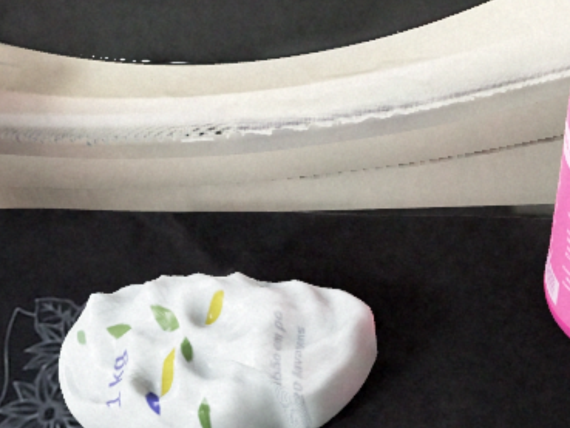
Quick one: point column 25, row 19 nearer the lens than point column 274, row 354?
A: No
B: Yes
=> A: No
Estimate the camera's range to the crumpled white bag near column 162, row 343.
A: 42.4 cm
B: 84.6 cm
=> A: 42.4 cm
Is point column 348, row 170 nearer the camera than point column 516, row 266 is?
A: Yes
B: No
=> B: No
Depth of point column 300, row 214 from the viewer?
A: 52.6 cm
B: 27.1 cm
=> A: 52.6 cm
